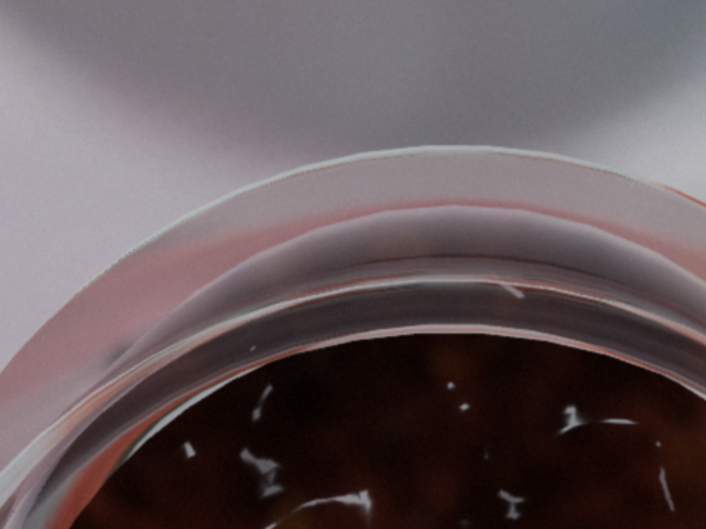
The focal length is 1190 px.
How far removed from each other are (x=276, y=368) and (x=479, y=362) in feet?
0.038

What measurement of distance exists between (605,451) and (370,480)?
0.013 metres

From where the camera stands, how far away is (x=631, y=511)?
6.6 cm

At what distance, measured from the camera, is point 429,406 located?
6.8cm

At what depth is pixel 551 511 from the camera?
0.067 metres

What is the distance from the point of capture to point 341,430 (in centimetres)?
6.7

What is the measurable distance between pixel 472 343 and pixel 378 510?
0.011 m

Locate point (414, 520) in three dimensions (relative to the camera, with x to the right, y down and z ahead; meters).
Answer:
(0.003, 0.014, 0.067)

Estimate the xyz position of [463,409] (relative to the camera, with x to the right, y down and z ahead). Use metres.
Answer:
(0.006, 0.008, 0.068)

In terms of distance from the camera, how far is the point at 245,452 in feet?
0.220

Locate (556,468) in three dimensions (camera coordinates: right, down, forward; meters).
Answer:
(0.011, 0.011, 0.066)

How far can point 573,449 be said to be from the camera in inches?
2.57

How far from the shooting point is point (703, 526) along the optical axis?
65mm

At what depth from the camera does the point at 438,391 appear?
6.9 cm

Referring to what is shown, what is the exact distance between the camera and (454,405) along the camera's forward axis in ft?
0.224
